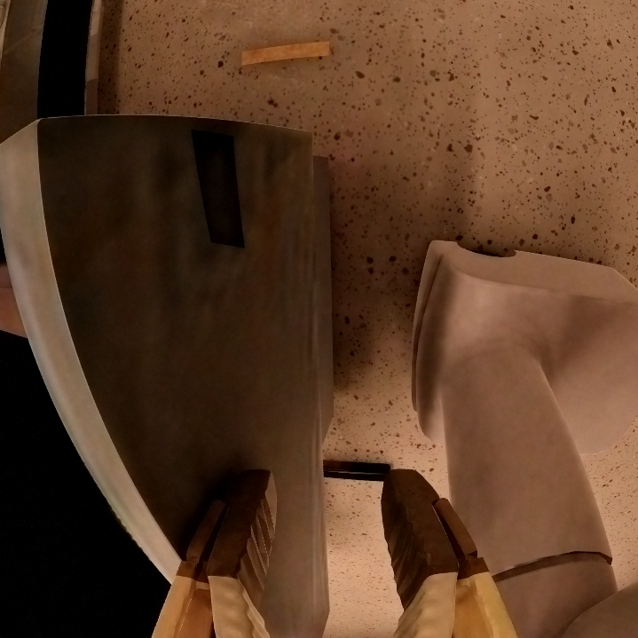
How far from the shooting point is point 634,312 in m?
0.416

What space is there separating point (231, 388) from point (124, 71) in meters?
1.127

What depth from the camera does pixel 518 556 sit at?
194mm

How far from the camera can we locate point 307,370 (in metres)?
0.193

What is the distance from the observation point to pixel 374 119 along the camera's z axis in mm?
660

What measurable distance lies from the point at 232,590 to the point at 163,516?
0.081 feet

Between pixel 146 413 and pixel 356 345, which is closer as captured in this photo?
pixel 146 413

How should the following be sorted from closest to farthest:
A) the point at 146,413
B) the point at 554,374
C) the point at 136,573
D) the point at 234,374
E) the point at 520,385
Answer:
the point at 146,413, the point at 234,374, the point at 520,385, the point at 136,573, the point at 554,374

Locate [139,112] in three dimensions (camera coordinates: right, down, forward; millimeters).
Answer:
(-520, -589, 774)

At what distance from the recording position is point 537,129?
567 mm

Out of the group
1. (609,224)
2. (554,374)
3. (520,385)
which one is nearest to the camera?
(520,385)

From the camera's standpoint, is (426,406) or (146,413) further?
(426,406)

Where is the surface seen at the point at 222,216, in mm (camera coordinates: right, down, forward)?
(-27, -28, 91)

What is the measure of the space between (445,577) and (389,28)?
0.866 m

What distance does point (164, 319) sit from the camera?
0.237 feet

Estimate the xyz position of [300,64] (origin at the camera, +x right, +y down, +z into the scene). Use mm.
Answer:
(-46, -583, 641)

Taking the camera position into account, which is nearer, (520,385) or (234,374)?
(234,374)

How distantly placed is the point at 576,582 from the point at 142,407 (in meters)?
0.294

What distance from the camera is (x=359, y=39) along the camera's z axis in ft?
1.922

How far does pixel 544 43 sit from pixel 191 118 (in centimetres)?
87.1

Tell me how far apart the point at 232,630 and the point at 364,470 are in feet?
3.526

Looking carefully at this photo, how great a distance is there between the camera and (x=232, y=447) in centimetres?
10.7

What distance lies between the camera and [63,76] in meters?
0.642
